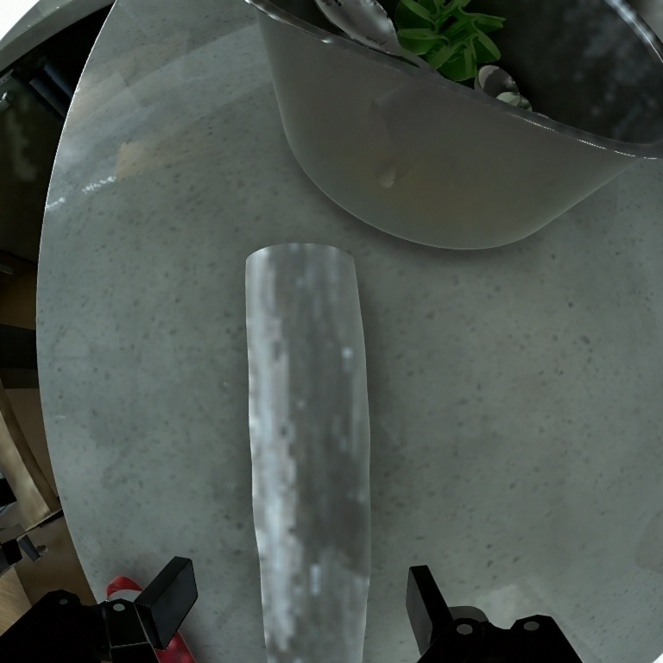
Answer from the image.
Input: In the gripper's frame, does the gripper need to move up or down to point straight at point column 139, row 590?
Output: The gripper should go down.
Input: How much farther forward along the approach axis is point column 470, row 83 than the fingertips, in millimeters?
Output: Approximately 12 mm.
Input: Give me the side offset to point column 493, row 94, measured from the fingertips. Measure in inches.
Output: 4.3 in to the right, approximately.
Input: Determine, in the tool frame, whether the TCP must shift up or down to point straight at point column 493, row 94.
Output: Shift up.
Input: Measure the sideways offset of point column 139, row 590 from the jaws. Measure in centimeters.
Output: From here, 8.7 cm to the left.
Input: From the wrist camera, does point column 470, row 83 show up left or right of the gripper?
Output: Easy: right.
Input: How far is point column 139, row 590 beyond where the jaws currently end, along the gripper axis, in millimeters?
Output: It's 8 mm.
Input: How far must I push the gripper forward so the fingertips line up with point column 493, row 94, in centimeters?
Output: 1.0 cm ahead.
